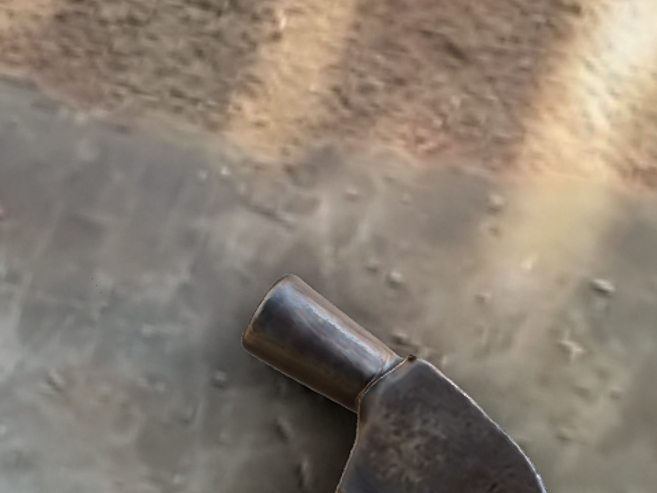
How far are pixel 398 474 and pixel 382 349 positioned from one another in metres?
0.035

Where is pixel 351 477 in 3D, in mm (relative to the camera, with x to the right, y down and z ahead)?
(6, 63, 213)

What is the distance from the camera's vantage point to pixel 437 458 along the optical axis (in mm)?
209

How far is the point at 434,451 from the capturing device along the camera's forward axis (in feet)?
0.687

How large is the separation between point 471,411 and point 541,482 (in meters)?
0.025

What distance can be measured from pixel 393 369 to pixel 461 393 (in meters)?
0.020

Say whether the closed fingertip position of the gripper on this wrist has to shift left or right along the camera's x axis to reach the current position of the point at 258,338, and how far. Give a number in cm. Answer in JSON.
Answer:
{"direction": "left", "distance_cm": 2.1}

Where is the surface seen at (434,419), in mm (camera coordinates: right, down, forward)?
(29, 47, 211)

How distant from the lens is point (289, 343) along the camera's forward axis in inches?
8.64

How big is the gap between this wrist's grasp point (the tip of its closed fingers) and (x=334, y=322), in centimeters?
13.2

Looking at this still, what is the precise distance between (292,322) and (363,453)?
0.134 feet

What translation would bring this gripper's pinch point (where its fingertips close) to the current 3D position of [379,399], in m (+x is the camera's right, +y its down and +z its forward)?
(0.013, 0.057, 0.117)

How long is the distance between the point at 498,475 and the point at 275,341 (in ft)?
0.231

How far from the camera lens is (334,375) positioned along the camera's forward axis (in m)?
0.218

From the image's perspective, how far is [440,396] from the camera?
212 mm

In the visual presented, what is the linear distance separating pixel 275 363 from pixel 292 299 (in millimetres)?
19

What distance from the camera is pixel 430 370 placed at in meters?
0.214

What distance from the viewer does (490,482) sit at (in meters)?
0.205

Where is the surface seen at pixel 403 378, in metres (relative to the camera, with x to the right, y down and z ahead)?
(0.020, 0.036, 0.214)

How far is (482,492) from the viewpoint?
0.673 ft

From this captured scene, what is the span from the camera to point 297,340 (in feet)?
0.719
